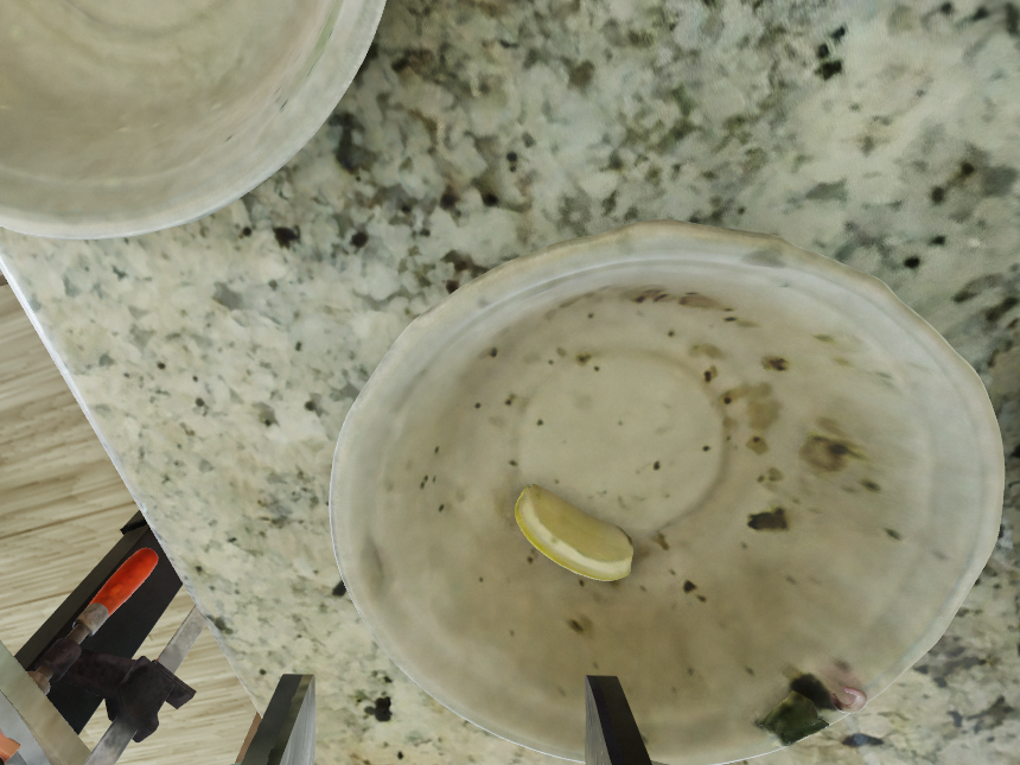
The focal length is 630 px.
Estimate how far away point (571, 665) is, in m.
0.252
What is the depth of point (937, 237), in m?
0.219
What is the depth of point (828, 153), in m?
0.213
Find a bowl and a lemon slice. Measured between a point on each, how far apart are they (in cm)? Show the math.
Bowl: at (748, 371), depth ~ 23.8 cm
Lemon slice: at (552, 522), depth ~ 25.5 cm
Gap in the image plane ~ 9.6 cm
Depth gap = 25.5 - 23.8 = 1.7 cm
Total distance = sqrt(gap in the image plane**2 + depth gap**2) = sqrt(9.6**2 + 1.7**2) = 9.7 cm
